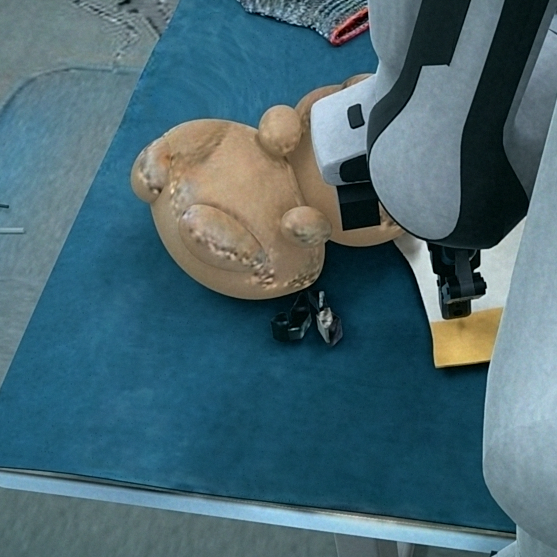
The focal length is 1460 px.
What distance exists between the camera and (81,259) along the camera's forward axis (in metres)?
1.202

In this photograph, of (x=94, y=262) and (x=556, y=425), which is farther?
(x=94, y=262)

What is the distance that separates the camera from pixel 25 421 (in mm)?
1091

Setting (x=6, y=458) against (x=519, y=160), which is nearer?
(x=519, y=160)

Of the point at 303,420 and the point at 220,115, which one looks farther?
the point at 220,115

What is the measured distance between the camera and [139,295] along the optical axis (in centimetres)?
116.5

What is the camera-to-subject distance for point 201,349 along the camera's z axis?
1117 millimetres

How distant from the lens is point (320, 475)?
40.29 inches

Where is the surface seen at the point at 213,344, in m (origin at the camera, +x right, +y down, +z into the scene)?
(-0.050, 0.050, 1.120)

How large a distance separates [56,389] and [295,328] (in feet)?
0.612

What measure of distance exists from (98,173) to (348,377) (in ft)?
1.075

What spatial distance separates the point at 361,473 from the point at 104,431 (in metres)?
0.195

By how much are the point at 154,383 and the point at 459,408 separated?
23.0 centimetres

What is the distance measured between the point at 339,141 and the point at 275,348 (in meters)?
0.232

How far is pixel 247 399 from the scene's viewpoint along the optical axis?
1.078 metres

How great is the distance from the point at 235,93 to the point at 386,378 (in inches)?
14.40

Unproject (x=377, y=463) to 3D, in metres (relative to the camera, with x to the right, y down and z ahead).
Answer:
(0.069, 0.130, 1.024)

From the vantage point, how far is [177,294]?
1.161m

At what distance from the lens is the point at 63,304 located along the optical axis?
116.9 cm

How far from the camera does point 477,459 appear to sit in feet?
3.331

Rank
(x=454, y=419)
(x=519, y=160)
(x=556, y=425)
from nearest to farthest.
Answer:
1. (x=556, y=425)
2. (x=519, y=160)
3. (x=454, y=419)

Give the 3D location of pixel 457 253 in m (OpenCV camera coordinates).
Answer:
(0.120, -0.017, 0.982)

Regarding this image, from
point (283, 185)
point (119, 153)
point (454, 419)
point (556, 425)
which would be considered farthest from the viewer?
point (119, 153)
